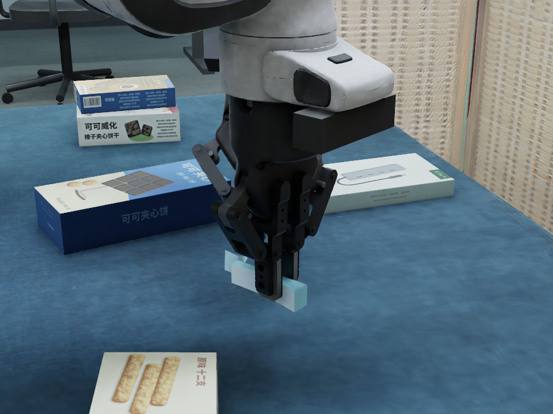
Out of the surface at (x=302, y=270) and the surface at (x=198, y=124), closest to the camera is the surface at (x=302, y=270).
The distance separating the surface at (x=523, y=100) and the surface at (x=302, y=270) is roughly 92 cm.
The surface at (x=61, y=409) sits 68 cm from the camera.
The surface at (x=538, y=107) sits 162 cm from the camera.
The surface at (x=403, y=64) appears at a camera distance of 174 cm.
